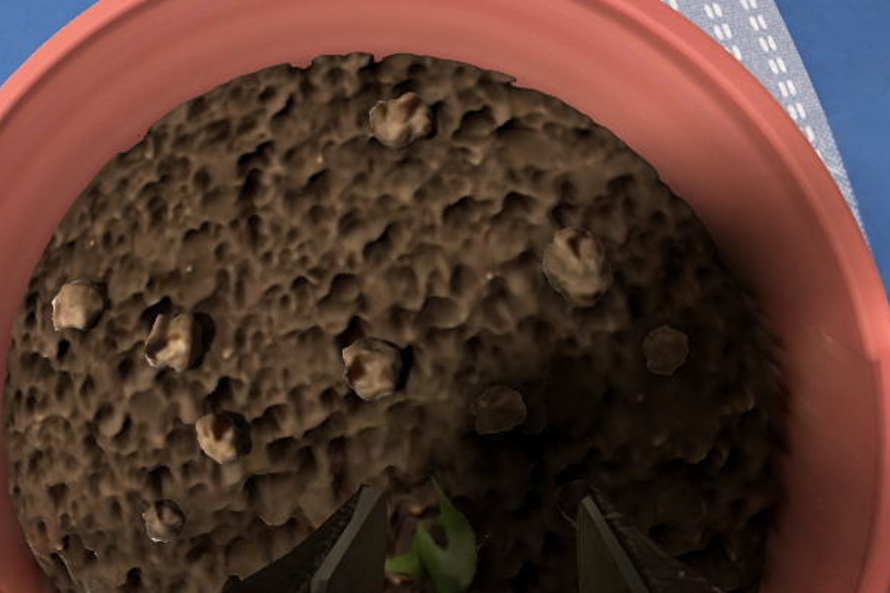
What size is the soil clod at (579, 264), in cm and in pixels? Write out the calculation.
Physical span ≈ 2.2 cm
Endpoints: (553, 238), (605, 290)
Span in the image = √((605 - 553)² + (290 - 238)²) = 74 px
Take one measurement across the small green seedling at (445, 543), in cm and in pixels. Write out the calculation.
Physical span ≈ 2.2 cm
Endpoints: (414, 527), (477, 561)
Span in the image = √((477 - 414)² + (561 - 527)²) = 72 px
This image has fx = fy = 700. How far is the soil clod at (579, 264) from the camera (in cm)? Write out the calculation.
Distance from the camera = focal length × physical span / span in the image = 700 × 2.2 / 74 = 20.8 cm
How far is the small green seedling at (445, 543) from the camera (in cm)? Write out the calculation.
Distance from the camera = focal length × physical span / span in the image = 700 × 2.2 / 72 = 21.4 cm
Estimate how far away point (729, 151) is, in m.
0.187
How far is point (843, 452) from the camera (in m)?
0.175
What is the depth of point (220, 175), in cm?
22.2
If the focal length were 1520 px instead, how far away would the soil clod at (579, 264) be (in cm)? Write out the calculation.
Distance from the camera = focal length × physical span / span in the image = 1520 × 2.2 / 74 = 45.2 cm
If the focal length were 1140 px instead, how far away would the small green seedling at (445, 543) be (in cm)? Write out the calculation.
Distance from the camera = focal length × physical span / span in the image = 1140 × 2.2 / 72 = 34.8 cm
